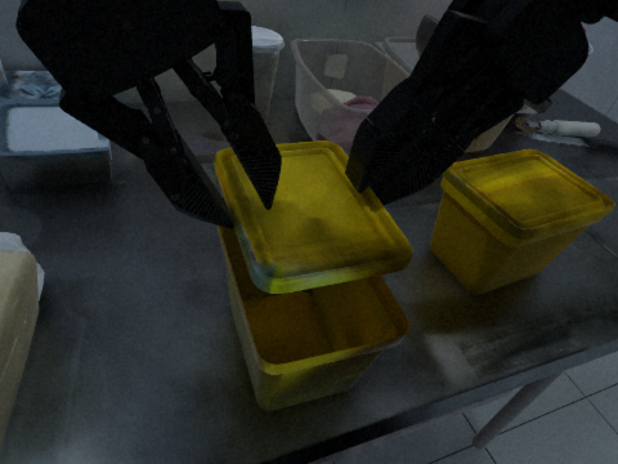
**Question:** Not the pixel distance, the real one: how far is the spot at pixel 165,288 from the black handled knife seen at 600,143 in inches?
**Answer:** 32.5

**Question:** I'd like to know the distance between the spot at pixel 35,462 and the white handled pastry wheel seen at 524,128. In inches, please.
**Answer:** 34.0

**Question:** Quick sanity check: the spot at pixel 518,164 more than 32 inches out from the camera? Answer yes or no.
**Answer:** no

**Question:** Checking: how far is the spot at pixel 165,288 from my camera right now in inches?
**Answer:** 16.9

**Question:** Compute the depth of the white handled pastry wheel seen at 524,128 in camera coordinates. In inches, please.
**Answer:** 32.2

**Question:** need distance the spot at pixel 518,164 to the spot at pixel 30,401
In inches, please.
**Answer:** 20.8

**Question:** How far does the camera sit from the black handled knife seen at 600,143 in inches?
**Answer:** 32.4

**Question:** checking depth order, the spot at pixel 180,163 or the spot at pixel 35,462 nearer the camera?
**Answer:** spot at pixel 180,163

